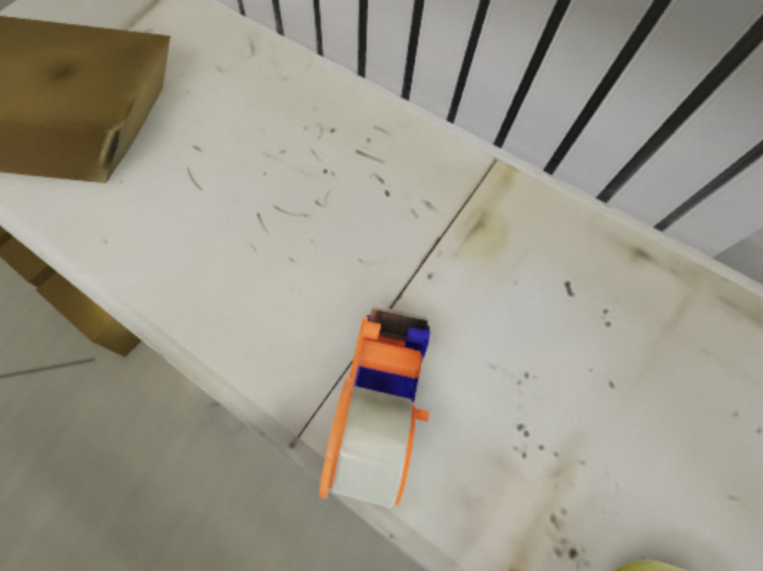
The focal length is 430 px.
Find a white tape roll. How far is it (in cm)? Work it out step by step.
Pixel: (365, 432)
Edges: (362, 500), (386, 393)
Size in pixels = √((386 − 362)² + (500 − 393)²) = 110 px
Actual size ≈ 7.6 cm
Distance = focal length × actual size ÷ size in pixels = 430 × 7.6 ÷ 110 = 29.7 cm
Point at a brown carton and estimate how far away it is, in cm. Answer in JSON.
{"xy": [82, 75], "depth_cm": 48.8}
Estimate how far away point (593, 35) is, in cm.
38.1
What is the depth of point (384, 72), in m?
0.56
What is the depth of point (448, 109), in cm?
54.5
